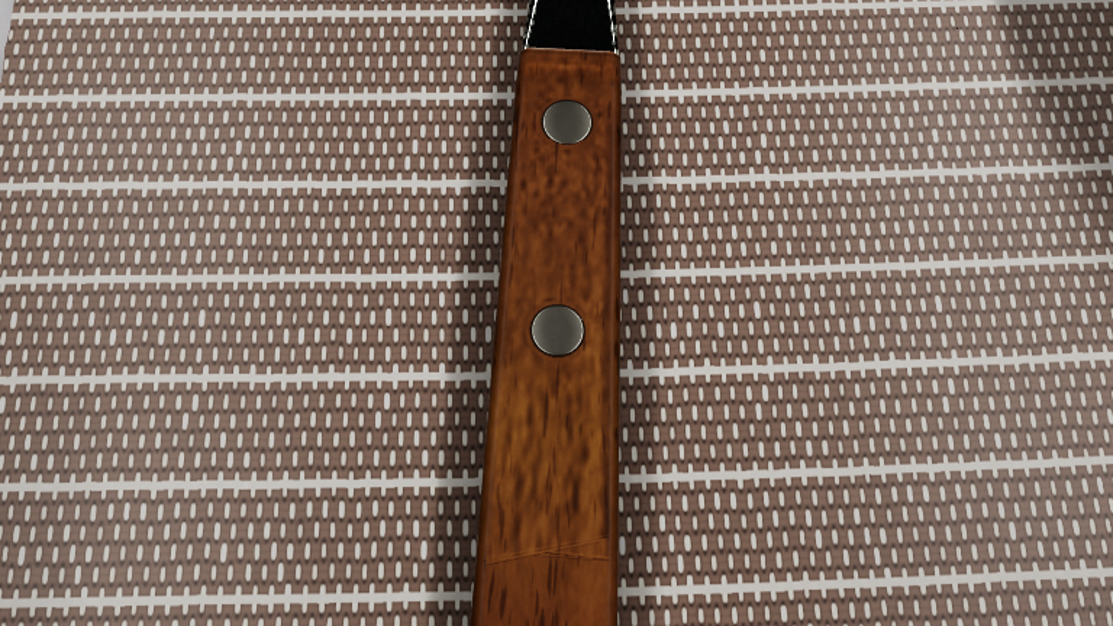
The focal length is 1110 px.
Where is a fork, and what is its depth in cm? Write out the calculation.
Pixel: (554, 196)
Opposite edges: (495, 311), (620, 315)
Apparent size = √((620 - 495)² + (315 - 311)²) = 125 px
Actual size ≈ 1.4 cm
Distance from the camera = focal length · actual size / apparent size = 1110 · 1.4 / 125 = 12.4 cm
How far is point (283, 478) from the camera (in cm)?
13.1
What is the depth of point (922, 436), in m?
0.134
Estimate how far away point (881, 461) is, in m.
0.133
